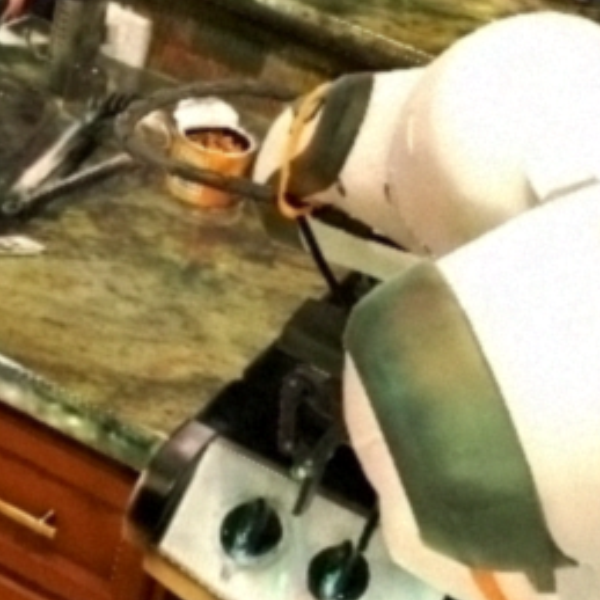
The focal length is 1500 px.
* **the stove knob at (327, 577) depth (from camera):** 43.2in
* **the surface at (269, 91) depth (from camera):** 36.7in
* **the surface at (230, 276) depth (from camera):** 55.9in
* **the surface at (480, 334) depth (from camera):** 18.4in
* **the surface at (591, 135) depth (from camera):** 20.8in
